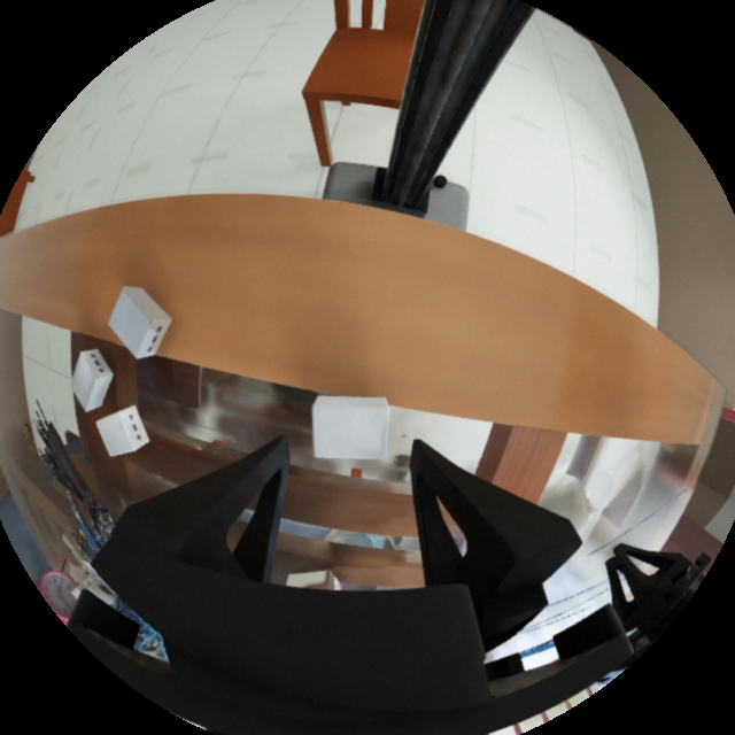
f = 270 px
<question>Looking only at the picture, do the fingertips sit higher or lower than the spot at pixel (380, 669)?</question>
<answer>higher</answer>
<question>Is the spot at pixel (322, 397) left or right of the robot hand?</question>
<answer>left</answer>
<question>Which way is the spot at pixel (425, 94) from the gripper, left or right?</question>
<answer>right</answer>
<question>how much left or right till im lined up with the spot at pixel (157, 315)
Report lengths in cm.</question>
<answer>9.8 to the left</answer>
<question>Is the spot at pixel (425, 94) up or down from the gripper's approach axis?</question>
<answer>up</answer>
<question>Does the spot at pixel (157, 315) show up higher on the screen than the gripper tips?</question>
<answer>yes</answer>
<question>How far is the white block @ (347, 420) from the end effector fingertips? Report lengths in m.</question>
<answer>0.013</answer>
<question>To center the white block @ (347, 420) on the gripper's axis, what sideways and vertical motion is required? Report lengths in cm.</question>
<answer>0.1 to the left, then 1.2 up</answer>
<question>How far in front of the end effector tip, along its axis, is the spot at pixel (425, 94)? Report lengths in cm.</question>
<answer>27.7</answer>
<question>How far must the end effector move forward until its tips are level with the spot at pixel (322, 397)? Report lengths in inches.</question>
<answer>0.7</answer>
